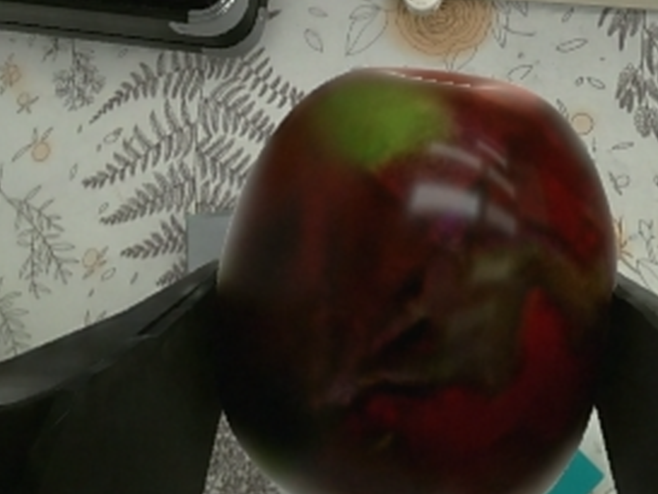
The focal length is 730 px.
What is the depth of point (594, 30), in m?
0.307
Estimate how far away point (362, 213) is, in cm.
10.8
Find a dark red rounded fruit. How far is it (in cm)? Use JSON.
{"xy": [379, 372], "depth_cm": 10.8}
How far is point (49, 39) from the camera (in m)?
0.339
